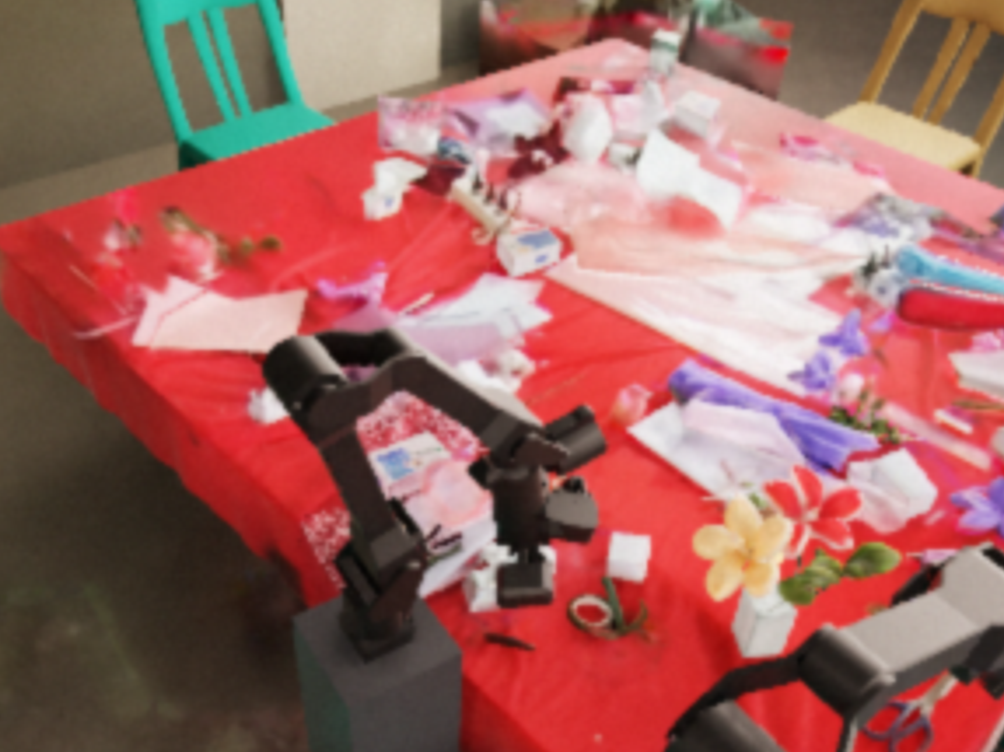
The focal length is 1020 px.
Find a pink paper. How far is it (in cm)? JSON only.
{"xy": [204, 323], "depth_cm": 174.9}
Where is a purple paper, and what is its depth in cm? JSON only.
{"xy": [841, 442], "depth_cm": 150.0}
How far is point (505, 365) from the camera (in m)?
1.634
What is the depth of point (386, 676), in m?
1.087
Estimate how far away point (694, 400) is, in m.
1.578
